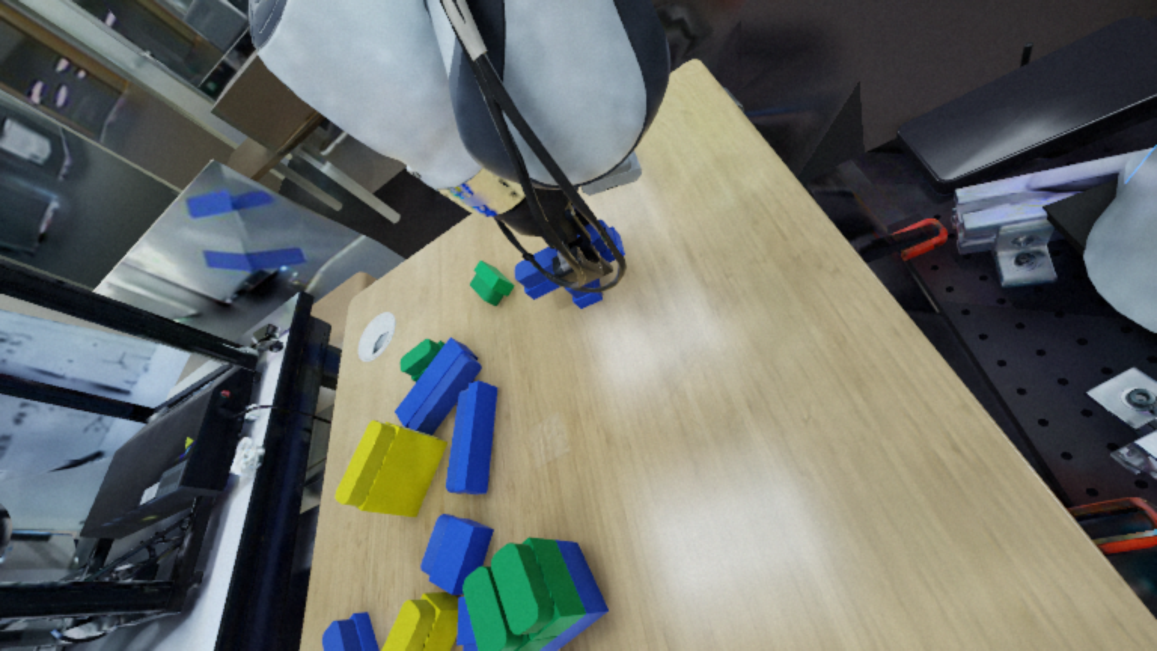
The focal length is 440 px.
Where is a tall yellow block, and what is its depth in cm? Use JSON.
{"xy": [368, 482], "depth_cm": 48.9}
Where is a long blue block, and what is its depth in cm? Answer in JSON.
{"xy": [475, 460], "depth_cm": 49.8}
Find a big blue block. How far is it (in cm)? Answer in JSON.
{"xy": [443, 395], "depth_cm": 56.9}
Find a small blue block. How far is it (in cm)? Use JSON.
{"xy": [457, 555], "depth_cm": 44.7}
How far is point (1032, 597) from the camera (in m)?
0.259
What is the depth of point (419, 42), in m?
0.232
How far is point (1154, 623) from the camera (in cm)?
23.4
